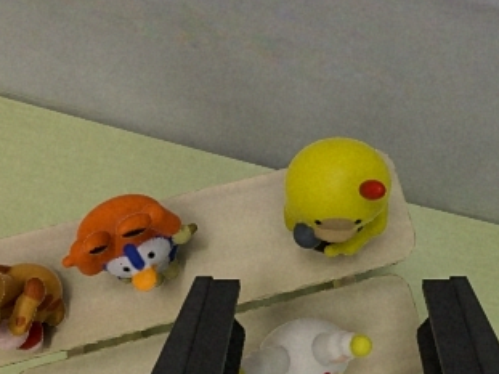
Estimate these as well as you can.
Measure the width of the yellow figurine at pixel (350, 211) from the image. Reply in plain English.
The width of the yellow figurine at pixel (350, 211) is 4 cm.
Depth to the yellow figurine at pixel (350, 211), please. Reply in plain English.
The camera sees the yellow figurine at pixel (350, 211) at a depth of 18 cm.
